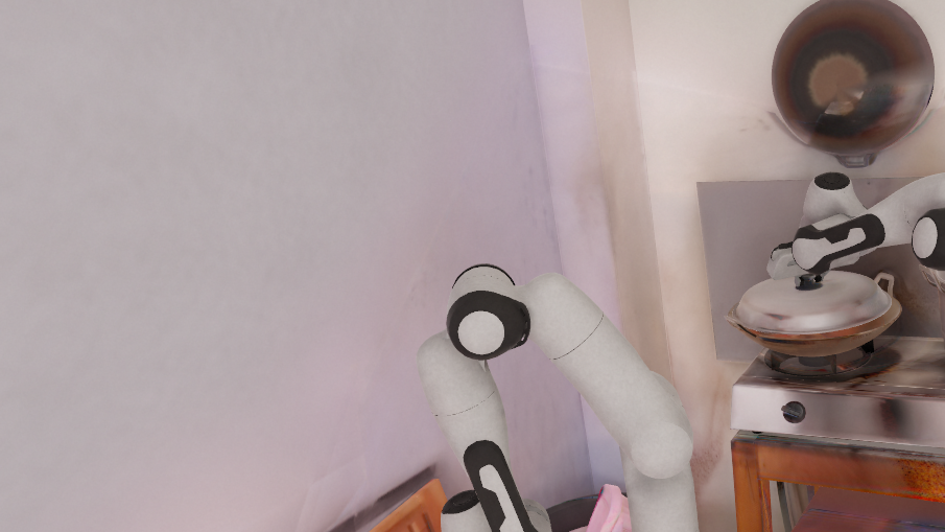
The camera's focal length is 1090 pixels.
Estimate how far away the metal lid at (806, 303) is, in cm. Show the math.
Actual span: about 33.9 cm
Edges: (732, 311), (889, 295)
Span in pixels = sqrt((889 - 732)^2 + (311 - 295)^2) = 158 px
Distance from the camera = focal length * actual span / span in pixels = 1090 * 33.9 / 158 = 233.9 cm
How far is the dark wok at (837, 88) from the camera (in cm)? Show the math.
Actual span: about 33.6 cm
Edges: (794, 132), (911, 15)
Span in pixels = sqrt((911 - 794)^2 + (132 - 15)^2) = 165 px
Distance from the camera = focal length * actual span / span in pixels = 1090 * 33.6 / 165 = 222.0 cm
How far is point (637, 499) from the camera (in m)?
1.74
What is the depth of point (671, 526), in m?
1.74
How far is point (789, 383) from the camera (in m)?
2.33
